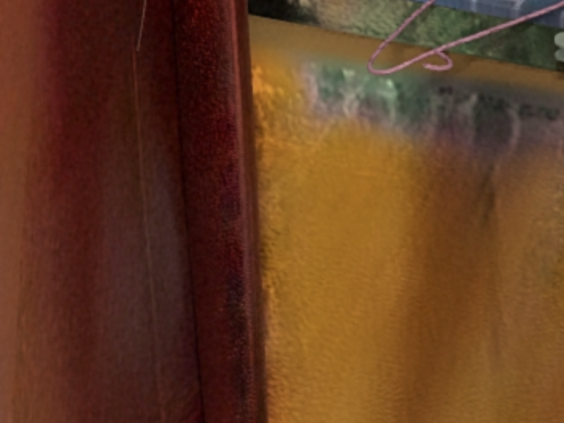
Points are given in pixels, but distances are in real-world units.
What's the length of the vector from pixel (220, 419) to pixel (250, 58)?
~0.37 m

Estimate depth: pixel (2, 83).
~2.52 m

Could you check if pixel (84, 263) is closer to the camera than 1.3 m? Write 1 for yes and 0 for no.
0

At what distance from the camera does pixel (250, 58) appear?
~2.80 m

